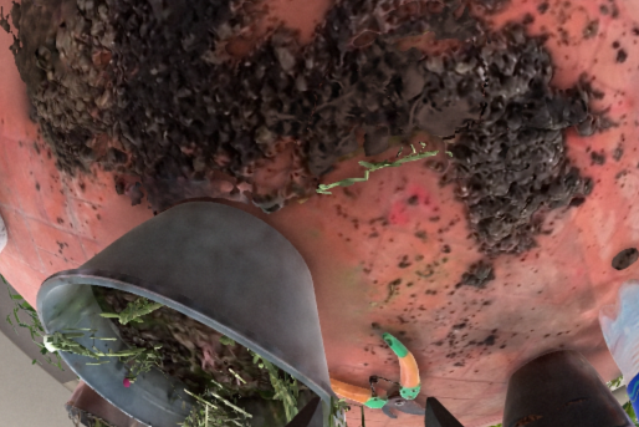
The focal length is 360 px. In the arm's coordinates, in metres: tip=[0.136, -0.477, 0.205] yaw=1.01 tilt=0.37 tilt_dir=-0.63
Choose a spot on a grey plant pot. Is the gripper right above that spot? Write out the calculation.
Grey plant pot: pixel (206, 275)
Where the gripper would land: (378, 212)
Gap right in the image ≈ -0.082 m
Gap up in the image ≈ 0.020 m, after correcting for the viewing angle (in raw pixels, the point is below the landing spot)
Image right, in the arm's axes = (cos(yaw), sin(yaw)) = (cos(1.01), sin(1.01)) = (0.532, 0.847)
Image up, in the arm's axes = (-sin(yaw), cos(yaw)) = (-0.847, 0.532)
Move = gap right × image right + gap up × image up = -0.082 × (0.532, 0.847) + 0.020 × (-0.847, 0.532) = (-0.061, -0.059) m
Target = tip + move = (0.136, -0.477) + (-0.061, -0.059) = (0.075, -0.536) m
Distance to move = √((-0.061)² + (-0.059)²) = 0.085 m
Lined up (within 0.02 m)? 0.085 ≥ 0.02, so no
